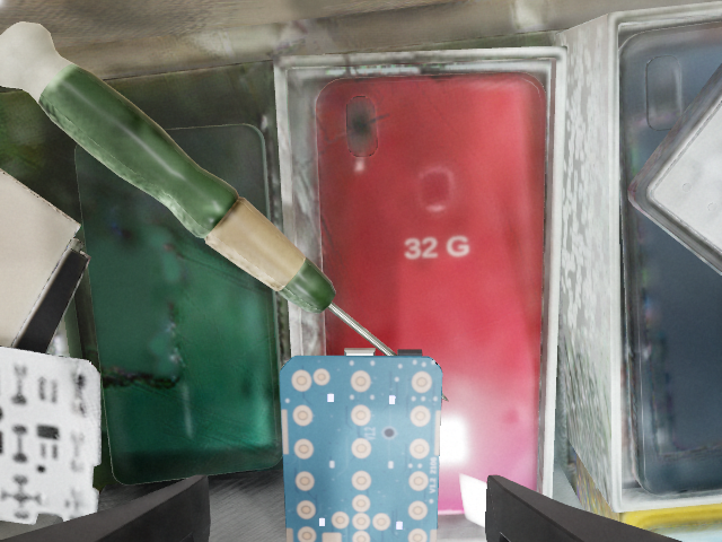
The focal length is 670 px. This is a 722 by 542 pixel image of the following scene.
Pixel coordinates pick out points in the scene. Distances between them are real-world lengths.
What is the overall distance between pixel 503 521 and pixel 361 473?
47 mm

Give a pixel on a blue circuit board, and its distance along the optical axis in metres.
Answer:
[343, 468], 0.171 metres

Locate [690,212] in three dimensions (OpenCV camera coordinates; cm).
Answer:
(7.7, -1.4, 15.7)

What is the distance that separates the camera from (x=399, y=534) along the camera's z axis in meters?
0.177

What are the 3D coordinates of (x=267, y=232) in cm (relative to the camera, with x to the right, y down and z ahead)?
(-2.1, -0.9, 15.2)

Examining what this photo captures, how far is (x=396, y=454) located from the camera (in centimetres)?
17.0

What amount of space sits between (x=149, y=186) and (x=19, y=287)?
46 millimetres

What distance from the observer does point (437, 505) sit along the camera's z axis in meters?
0.174

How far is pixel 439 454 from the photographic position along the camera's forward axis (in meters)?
0.170

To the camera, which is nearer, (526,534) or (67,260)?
(526,534)

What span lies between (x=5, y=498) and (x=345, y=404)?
95 millimetres

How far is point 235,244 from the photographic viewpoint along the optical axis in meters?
0.150

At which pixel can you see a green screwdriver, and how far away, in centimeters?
(191, 184), 14.7 centimeters

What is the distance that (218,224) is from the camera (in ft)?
0.488

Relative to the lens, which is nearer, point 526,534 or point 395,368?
point 526,534

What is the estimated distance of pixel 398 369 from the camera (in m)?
0.163

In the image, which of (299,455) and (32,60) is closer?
(32,60)

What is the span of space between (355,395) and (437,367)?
2.1cm

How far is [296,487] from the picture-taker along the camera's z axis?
0.569ft
